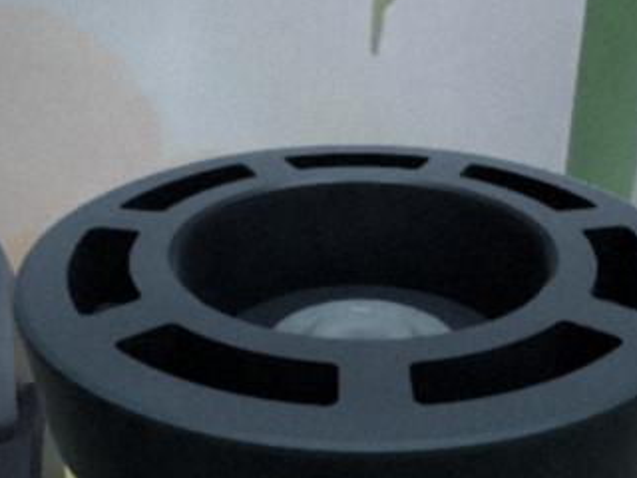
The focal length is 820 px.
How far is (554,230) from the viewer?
0.249ft

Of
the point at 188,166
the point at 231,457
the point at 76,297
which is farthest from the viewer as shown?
the point at 188,166

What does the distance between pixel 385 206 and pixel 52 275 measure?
0.037m

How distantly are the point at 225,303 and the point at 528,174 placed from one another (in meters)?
0.036

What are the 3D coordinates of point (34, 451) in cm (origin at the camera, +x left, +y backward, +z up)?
(9.2, -27.5, -6.9)

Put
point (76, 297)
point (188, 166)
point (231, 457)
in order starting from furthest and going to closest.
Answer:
1. point (188, 166)
2. point (76, 297)
3. point (231, 457)

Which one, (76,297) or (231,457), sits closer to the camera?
(231,457)

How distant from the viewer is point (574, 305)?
6.3 centimetres

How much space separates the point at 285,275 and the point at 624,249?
0.118 ft

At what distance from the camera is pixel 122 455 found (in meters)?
0.054

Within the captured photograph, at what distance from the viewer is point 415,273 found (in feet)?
0.301

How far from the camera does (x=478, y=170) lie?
94mm

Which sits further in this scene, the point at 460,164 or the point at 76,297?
the point at 460,164

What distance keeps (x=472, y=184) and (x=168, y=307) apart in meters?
0.039

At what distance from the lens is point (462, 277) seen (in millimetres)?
88

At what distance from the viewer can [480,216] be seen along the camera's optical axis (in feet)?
0.279

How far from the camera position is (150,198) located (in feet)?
0.286

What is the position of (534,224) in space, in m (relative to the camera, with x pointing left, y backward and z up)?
(-0.021, -0.078, 0.001)

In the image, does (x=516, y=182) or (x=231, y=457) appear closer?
(x=231, y=457)

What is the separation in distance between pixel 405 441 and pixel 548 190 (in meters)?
0.048

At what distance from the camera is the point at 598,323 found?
6.0 cm

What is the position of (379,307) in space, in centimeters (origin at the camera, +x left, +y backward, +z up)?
(-0.6, -8.5, -0.7)
